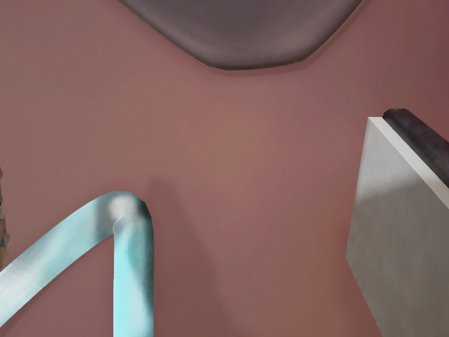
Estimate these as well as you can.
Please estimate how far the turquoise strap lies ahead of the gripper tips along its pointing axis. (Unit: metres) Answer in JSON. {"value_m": 0.063}
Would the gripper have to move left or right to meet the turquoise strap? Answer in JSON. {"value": "left"}
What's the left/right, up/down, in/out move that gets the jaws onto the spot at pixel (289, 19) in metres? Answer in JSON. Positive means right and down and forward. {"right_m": 0.030, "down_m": -0.011, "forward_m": 0.081}
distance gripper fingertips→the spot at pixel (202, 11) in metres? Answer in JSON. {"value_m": 0.083}
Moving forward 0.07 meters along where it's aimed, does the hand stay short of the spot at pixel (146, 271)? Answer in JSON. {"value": false}
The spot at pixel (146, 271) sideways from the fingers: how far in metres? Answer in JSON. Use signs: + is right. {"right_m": -0.009}
